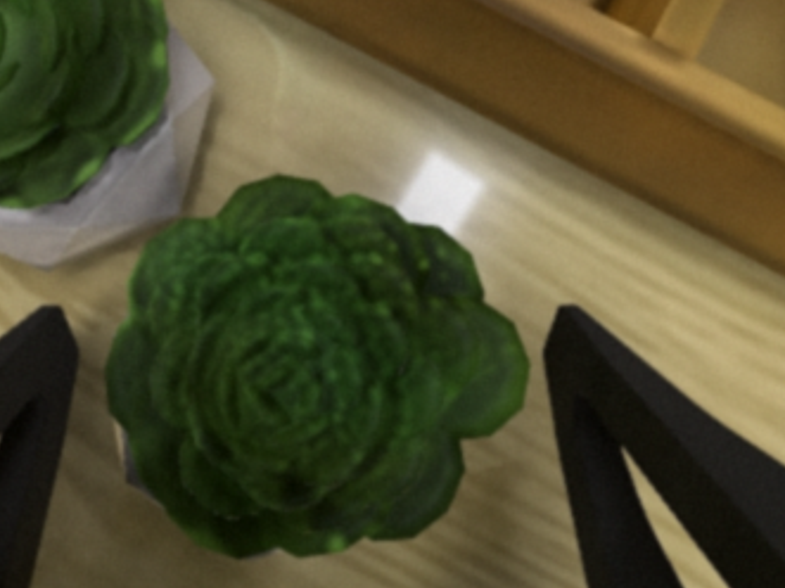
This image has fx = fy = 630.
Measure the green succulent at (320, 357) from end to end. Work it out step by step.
Actual size: about 6.4 cm
Edges: (253, 559), (373, 199)
Size in the image = sqrt((373 - 253)^2 + (559 - 199)^2) = 379 px
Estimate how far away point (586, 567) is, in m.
0.10
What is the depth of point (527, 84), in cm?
12.4
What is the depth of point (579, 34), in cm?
10.6
